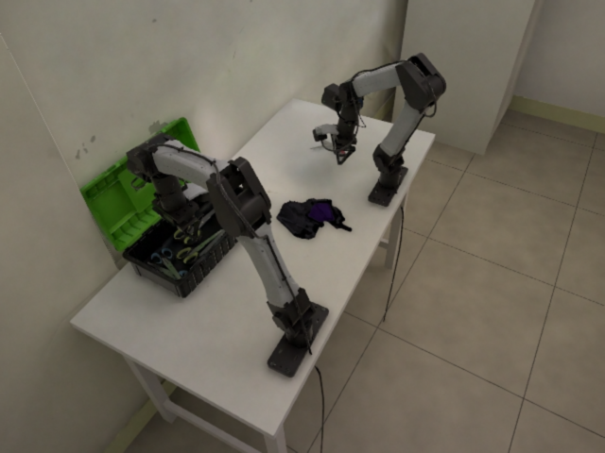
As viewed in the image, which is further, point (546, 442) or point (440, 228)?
point (440, 228)

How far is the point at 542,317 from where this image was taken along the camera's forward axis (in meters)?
1.939

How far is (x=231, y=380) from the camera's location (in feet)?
3.357

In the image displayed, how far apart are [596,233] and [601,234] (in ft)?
0.085

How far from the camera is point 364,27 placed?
2228 mm

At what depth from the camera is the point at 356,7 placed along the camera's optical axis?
2.071 m

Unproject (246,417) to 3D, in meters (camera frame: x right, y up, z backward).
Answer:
(-0.120, -0.409, -0.965)

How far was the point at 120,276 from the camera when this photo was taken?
1.237m

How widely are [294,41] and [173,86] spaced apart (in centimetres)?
64.7

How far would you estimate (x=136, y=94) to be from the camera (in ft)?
3.765

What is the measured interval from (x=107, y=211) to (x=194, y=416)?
77.7 centimetres

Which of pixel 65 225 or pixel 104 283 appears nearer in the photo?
pixel 65 225

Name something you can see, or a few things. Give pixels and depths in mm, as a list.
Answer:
- green handled scissors (190,252): 1278 mm

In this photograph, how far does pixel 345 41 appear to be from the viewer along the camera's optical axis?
2.096 metres

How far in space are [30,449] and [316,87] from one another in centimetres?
165.5

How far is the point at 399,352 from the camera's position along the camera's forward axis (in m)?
1.843

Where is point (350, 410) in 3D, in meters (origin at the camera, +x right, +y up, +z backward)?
(0.178, -0.686, -1.686)

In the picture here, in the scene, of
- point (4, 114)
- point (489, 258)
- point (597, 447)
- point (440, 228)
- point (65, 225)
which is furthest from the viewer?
point (440, 228)
